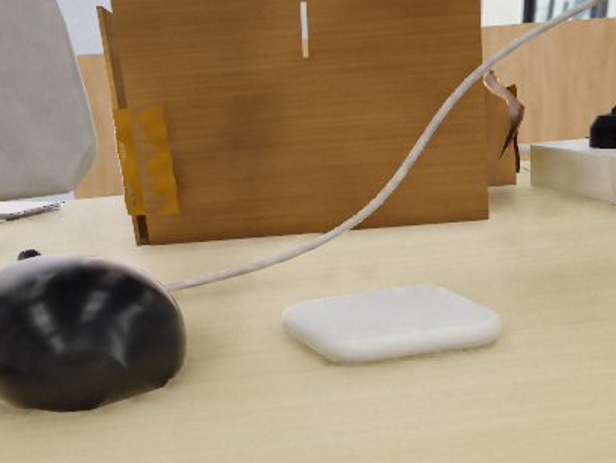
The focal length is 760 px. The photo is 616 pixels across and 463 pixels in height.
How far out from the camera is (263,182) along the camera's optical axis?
0.426m

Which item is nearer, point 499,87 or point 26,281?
point 26,281

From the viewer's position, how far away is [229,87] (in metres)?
0.418

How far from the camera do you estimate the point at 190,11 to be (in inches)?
16.25

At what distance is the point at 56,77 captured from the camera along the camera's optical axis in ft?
0.643

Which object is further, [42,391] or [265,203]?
[265,203]

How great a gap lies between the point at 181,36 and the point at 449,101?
155mm

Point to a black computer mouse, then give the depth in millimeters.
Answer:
[56, 343], 207 millimeters

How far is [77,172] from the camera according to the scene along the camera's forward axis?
0.202 meters

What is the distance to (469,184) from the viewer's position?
1.366 ft

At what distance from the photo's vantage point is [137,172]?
0.432 m

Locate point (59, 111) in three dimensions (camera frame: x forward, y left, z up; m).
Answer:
(0.198, 0.060, 0.028)

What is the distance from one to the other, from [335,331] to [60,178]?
86 mm

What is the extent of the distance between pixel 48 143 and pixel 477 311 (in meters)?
0.128

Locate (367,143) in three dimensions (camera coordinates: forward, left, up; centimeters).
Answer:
(41.7, -3.3, 4.7)

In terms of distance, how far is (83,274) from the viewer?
8.77 inches

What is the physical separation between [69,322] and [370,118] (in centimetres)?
24.2

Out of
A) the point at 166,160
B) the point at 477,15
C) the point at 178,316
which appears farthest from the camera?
the point at 166,160
